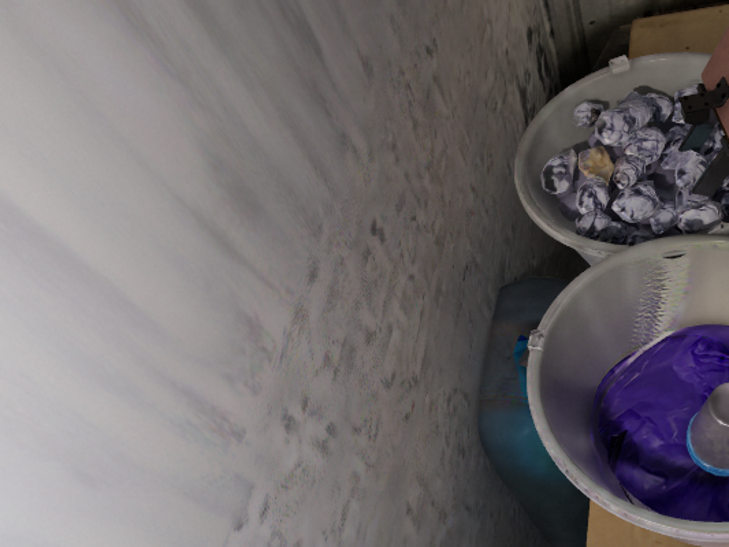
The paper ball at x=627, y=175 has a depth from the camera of 0.831 m.
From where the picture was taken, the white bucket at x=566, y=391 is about 0.776 m away.
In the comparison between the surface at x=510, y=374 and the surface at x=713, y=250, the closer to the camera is the surface at x=713, y=250.
